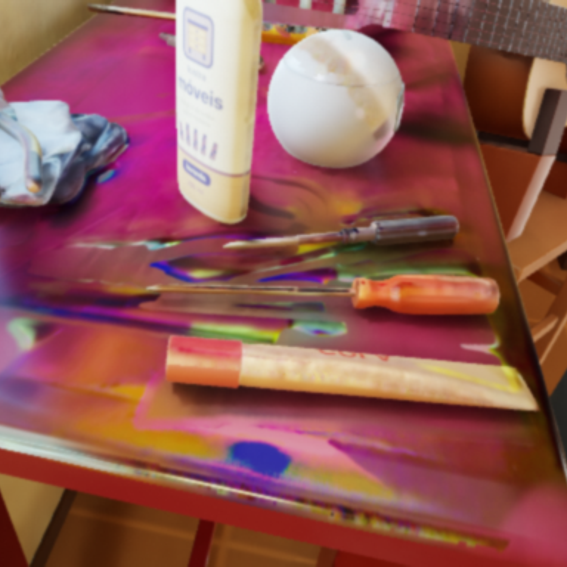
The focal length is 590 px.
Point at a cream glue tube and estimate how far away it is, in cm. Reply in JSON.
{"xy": [259, 368], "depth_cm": 26.9}
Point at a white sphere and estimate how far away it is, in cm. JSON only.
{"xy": [328, 98], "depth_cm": 41.0}
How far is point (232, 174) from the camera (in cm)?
36.0
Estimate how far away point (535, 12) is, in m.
0.705
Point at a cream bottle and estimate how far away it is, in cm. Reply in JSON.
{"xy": [222, 89], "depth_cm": 32.8}
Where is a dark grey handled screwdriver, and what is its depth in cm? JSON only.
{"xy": [383, 236], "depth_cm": 37.0}
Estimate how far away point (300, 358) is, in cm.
27.3
